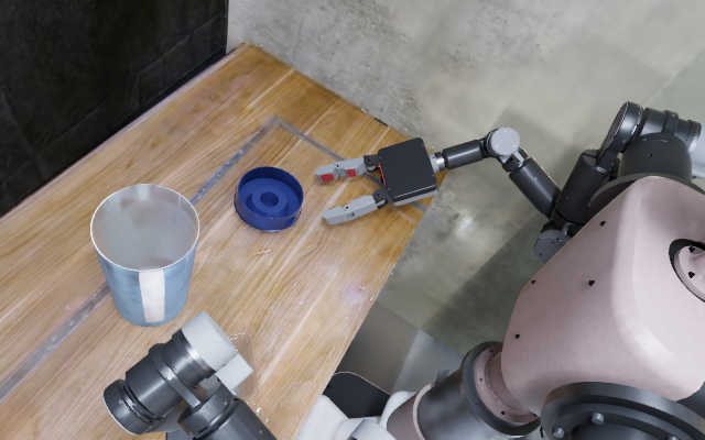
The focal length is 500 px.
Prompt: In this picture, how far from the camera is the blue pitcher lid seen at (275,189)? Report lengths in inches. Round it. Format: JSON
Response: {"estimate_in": 47}

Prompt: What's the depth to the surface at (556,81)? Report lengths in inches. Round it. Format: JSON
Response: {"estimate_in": 46}

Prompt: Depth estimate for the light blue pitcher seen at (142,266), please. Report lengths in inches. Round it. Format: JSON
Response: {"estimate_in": 40}

